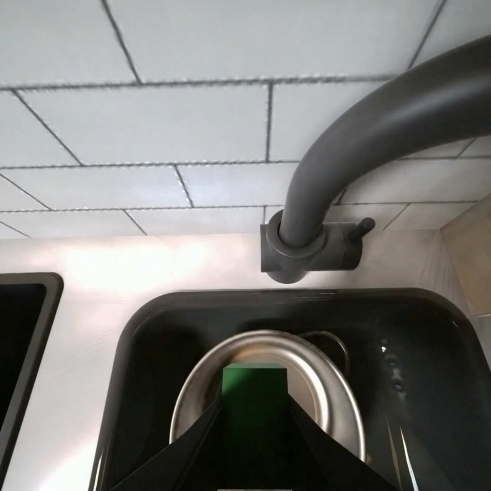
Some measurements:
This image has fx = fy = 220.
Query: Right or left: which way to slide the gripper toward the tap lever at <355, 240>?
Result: right
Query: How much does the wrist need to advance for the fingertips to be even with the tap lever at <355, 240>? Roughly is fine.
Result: 0.06 m
